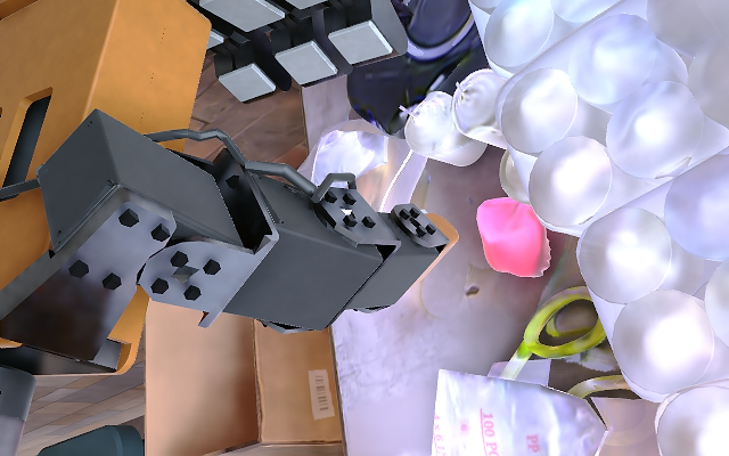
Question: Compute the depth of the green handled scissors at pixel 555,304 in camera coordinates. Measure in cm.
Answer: 38.9

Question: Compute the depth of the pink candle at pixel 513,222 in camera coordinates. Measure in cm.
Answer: 38.9

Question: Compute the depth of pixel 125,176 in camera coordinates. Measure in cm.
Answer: 16.8

